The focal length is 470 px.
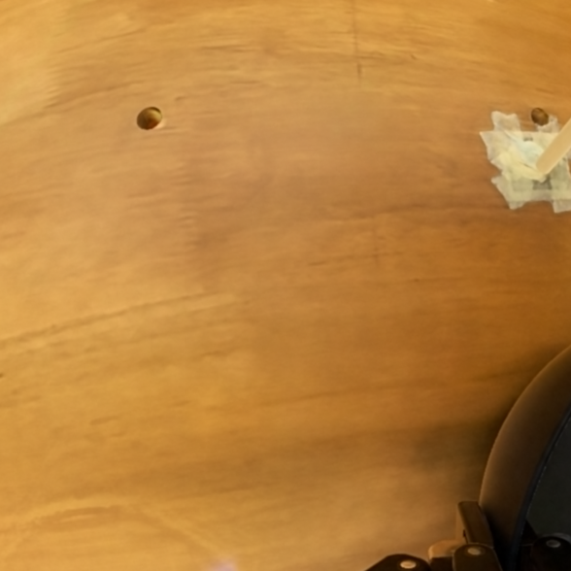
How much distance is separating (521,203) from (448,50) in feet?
0.242

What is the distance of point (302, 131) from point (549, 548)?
16.0cm

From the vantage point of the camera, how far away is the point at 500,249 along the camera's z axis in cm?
17.4

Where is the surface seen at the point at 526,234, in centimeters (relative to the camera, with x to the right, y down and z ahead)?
(9.6, -2.5, 17.6)

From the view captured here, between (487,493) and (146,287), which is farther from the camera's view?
(146,287)

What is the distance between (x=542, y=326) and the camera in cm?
17.3

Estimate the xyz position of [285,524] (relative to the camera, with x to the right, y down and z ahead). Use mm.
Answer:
(-3, 89, 162)

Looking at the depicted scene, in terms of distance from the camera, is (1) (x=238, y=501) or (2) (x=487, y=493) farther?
(1) (x=238, y=501)

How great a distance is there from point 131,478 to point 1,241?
10.4 centimetres

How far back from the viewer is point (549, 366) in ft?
0.463

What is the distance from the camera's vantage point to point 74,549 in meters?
0.156

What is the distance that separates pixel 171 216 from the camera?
0.550ft

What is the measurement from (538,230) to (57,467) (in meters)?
0.214

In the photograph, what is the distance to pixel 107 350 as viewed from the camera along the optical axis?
0.163 meters

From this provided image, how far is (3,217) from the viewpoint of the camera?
0.164 m

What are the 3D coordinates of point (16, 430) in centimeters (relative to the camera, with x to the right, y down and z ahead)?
(-10.8, 4.7, 15.9)

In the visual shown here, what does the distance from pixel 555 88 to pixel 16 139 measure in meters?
0.227

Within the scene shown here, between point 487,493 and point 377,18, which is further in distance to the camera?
point 377,18

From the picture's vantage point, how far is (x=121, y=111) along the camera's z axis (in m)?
0.169

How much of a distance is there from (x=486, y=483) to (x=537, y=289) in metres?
0.084

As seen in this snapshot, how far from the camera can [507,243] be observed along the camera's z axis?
0.175m
